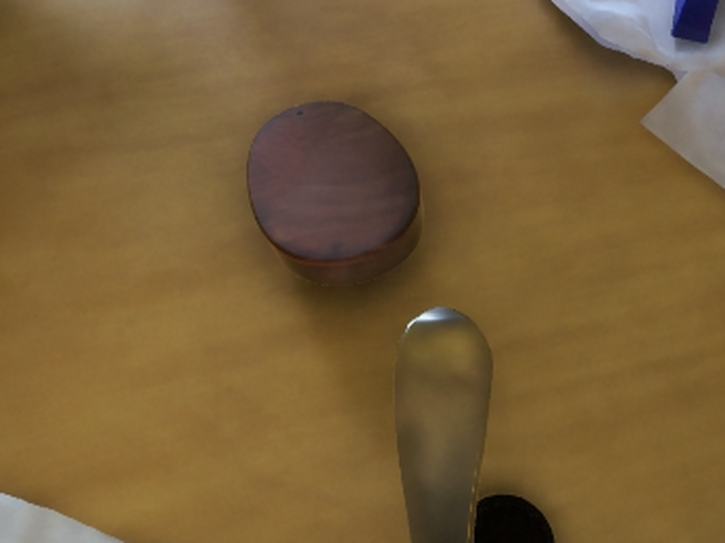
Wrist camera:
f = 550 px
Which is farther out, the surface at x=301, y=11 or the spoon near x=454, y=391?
surface at x=301, y=11

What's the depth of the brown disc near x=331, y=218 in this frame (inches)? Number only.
6.8

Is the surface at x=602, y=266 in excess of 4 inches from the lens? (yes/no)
yes

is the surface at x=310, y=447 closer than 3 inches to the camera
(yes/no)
no

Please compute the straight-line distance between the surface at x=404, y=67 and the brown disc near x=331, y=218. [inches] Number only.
3.6

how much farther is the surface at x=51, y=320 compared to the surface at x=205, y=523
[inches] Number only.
1.0

